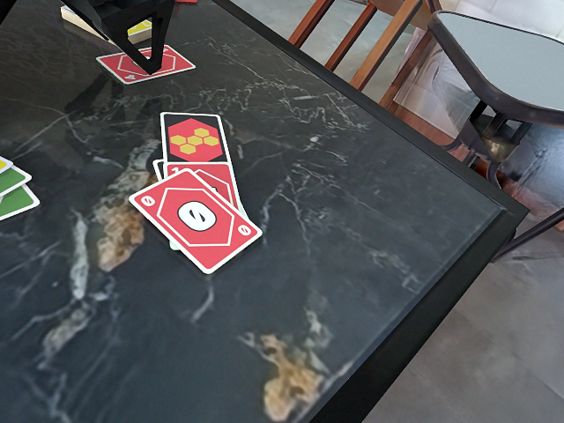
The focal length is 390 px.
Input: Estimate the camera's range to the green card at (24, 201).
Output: It's roughly 27.0 cm from the lens.
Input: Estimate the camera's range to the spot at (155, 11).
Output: It's roughly 32.5 cm from the lens.
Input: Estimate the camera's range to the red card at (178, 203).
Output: It's roughly 29.2 cm from the lens.
